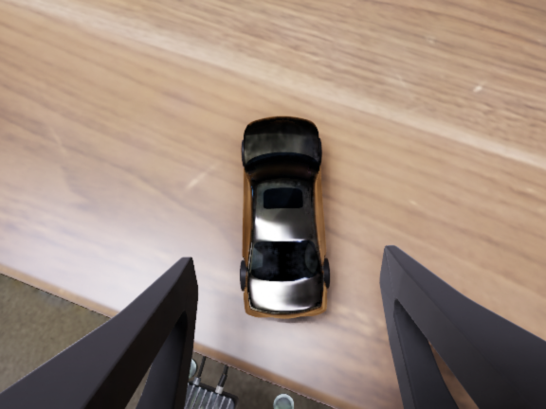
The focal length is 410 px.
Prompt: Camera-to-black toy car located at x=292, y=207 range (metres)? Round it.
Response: 0.13

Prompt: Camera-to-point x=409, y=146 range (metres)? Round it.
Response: 0.16

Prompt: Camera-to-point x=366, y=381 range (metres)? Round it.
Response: 0.13

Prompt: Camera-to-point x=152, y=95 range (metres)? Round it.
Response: 0.17

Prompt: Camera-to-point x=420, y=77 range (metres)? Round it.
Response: 0.17

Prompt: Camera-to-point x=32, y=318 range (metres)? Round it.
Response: 1.00

